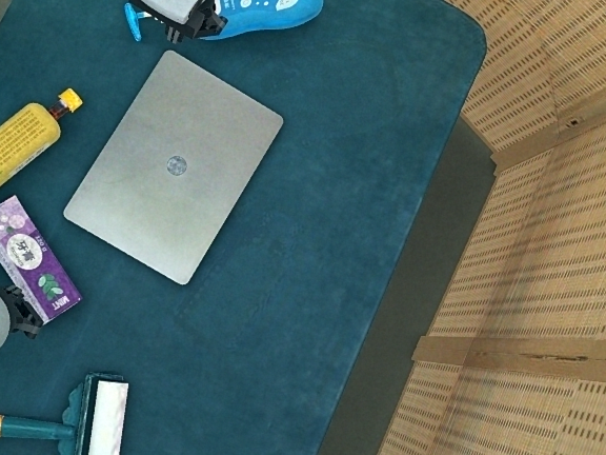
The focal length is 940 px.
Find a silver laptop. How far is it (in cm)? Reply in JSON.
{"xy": [169, 226], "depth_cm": 141.2}
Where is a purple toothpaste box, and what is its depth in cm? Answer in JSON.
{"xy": [11, 239], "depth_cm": 136.3}
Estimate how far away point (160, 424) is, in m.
1.389
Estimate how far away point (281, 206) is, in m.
1.461
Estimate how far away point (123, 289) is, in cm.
140.4
